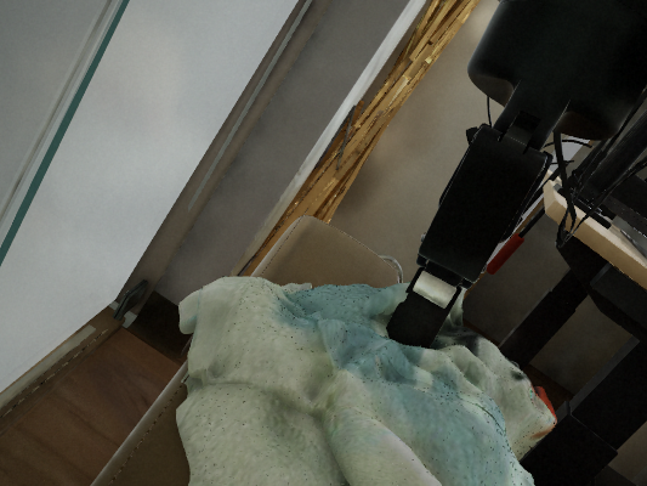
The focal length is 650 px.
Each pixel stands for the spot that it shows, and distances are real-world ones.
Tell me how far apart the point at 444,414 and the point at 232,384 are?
3.17 inches

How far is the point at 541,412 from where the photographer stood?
303 millimetres

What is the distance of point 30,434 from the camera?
1119 millimetres

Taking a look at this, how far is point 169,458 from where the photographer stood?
0.737 ft

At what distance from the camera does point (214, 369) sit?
259 mm

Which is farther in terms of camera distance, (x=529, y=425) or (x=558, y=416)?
(x=558, y=416)

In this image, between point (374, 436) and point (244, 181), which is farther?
point (244, 181)

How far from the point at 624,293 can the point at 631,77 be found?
489mm

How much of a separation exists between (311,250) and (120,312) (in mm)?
1046

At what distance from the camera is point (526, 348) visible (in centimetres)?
152.4

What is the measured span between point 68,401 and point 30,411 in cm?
8.3

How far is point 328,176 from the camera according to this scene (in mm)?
2043

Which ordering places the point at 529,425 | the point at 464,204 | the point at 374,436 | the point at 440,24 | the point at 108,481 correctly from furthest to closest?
the point at 440,24
the point at 529,425
the point at 464,204
the point at 374,436
the point at 108,481

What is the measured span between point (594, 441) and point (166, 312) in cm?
102.6

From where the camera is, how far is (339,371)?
0.810 feet

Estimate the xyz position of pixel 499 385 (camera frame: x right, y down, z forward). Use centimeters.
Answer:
(7.9, 6.4, 29.6)

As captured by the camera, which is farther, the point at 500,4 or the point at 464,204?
the point at 500,4

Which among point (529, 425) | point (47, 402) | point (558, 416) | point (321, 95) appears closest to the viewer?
point (529, 425)

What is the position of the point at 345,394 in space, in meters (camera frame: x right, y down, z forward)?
(0.008, 0.056, 0.242)

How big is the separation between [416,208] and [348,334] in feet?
6.49

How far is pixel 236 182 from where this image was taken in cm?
143.3

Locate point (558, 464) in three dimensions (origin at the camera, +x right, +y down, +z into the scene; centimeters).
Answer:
(28.3, 26.6, 79.1)

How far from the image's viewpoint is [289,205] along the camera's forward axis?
2.05 m
